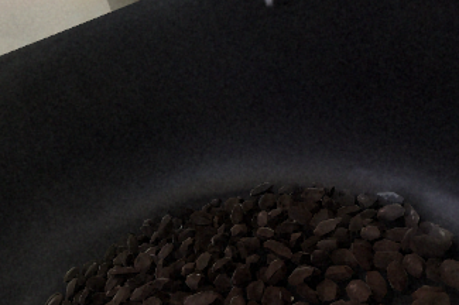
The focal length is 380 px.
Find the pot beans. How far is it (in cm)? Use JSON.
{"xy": [387, 259], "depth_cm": 12.1}
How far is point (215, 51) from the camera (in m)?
0.184
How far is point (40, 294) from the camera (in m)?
0.179
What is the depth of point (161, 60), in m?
0.194
